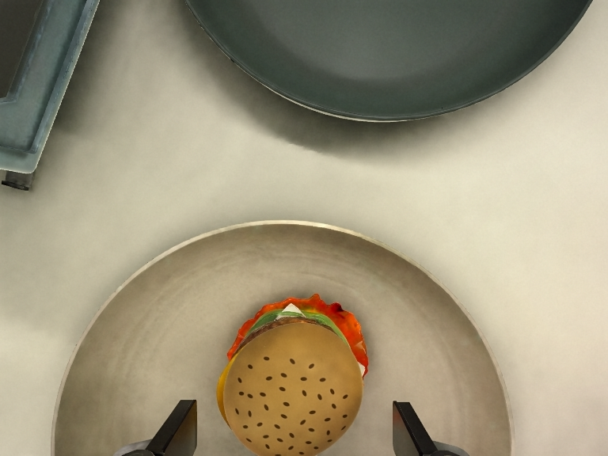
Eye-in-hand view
Input: Which object, the spot at pixel (594, 233) or the toy hamburger at pixel (296, 350), has more distance to the camera?
Output: spot at pixel (594, 233)
Input: Could you tell me how far apart the toy hamburger at pixel (296, 350) and the spot at pixel (32, 318) really are? Measure in centimeters. Leave out the unit.
Output: 18.2
Input: How far into the scene is the spot at pixel (56, 123), counting from the camera? Measure in centimeters. Leave out the unit.
Output: 22.6
Input: Is distance camera to the spot at pixel (532, 31) smaller than 10 cm? (Y/N)
Output: N.
Input: What's the z-distance of the spot at pixel (493, 254) from the camera? Measure in centimeters. Leave out the unit.
Output: 22.6
Input: Tell me how far into the scene the spot at pixel (397, 314) sits, measured from the camera. Measure in centimeters. Leave out the unit.
Output: 22.1
